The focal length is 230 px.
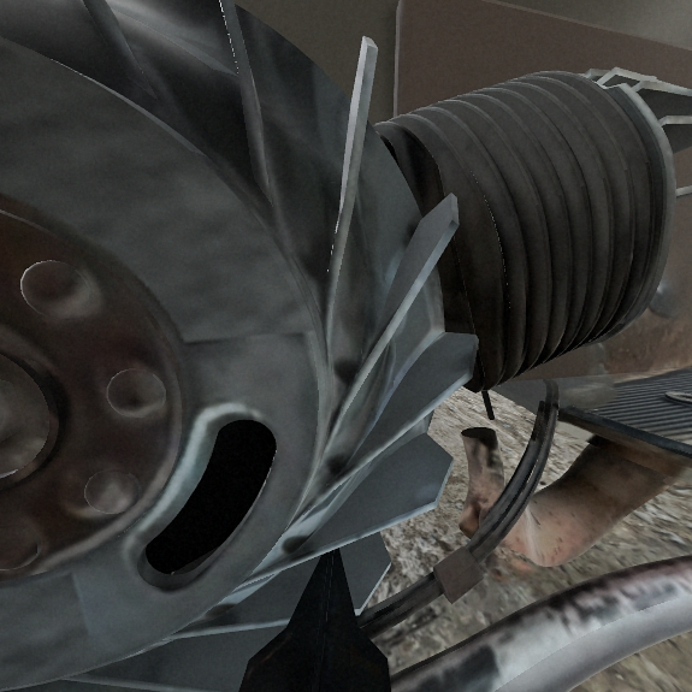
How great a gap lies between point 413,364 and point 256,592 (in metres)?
0.08

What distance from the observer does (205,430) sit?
0.04m

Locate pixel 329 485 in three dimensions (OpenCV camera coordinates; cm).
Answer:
(-0.4, 3.3, 5.5)

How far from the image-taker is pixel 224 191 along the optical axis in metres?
0.04

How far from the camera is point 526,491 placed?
110 millimetres

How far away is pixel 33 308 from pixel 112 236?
0.051ft

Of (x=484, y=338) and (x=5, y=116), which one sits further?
(x=484, y=338)

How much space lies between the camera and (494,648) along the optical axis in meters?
0.06

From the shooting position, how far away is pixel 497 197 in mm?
74

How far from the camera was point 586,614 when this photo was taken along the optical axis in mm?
61

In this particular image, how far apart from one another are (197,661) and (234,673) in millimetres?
10

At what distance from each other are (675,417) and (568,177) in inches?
8.84

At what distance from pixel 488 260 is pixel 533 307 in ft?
0.09

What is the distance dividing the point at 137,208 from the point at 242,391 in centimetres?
3.3

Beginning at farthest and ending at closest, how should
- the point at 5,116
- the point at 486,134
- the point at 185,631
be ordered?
the point at 486,134 → the point at 185,631 → the point at 5,116

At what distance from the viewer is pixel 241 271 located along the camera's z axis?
0.04 m

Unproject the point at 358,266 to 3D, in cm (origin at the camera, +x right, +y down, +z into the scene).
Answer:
(0.3, -1.8, 5.5)

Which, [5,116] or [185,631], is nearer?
[5,116]

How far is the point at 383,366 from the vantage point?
0.06 m

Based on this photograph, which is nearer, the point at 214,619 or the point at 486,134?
the point at 214,619

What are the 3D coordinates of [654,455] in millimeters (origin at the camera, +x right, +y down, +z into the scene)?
(181, 64, 134)

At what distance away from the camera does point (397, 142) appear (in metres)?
0.09

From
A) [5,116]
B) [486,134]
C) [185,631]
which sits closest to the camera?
[5,116]
